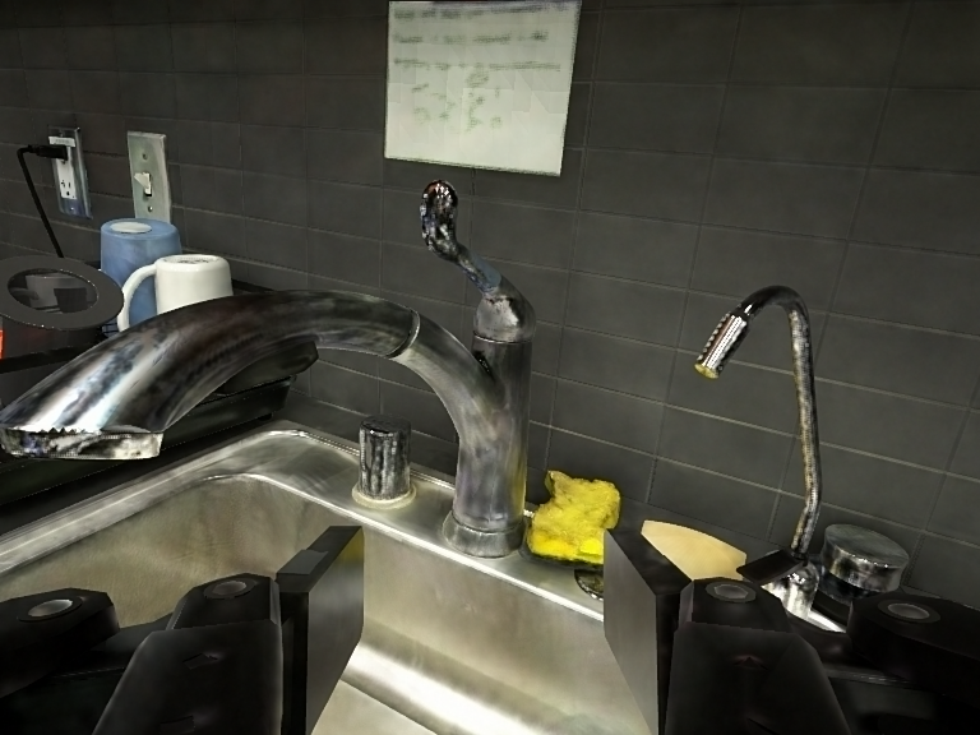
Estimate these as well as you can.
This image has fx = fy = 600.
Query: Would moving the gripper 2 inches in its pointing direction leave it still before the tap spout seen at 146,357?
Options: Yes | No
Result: Yes
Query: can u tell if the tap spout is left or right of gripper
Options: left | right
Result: left
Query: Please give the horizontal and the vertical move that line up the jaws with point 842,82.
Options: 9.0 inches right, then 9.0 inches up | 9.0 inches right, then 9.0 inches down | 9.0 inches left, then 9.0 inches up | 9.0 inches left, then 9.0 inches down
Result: 9.0 inches right, then 9.0 inches up
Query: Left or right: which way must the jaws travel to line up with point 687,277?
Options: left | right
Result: right
